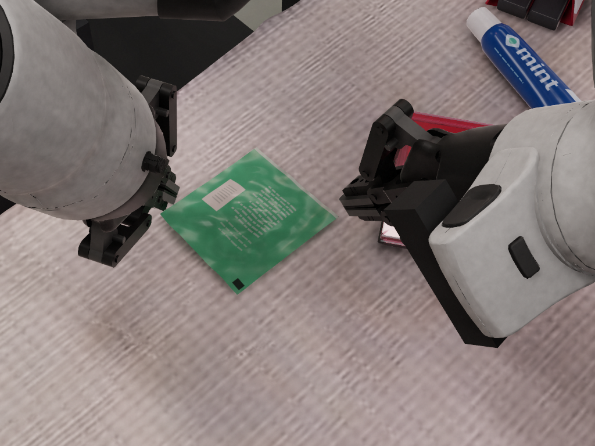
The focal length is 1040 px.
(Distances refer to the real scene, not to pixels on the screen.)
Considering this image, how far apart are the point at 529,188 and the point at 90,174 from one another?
21.5cm

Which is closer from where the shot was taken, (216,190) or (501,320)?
(501,320)

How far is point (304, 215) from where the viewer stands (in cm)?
77.8

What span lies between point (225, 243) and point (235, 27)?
37.91 inches

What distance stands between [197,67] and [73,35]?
114.9 centimetres

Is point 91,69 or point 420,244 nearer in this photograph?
point 91,69

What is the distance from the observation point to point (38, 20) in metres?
0.430

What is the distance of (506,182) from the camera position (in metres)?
0.504

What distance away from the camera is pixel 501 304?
0.507m

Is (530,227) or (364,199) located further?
(364,199)

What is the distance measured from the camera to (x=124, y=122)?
0.522m

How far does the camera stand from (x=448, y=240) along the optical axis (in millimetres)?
495

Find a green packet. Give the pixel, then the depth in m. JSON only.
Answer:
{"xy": [264, 208], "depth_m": 0.775}

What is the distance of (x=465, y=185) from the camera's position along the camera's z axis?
0.554m

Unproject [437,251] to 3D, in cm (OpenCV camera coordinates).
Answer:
(6.8, 1.4, 50.3)

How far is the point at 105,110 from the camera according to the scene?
0.497 m

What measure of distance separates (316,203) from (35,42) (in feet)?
1.273

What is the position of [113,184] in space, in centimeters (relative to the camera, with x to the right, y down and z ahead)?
(-9.5, -2.0, 53.7)
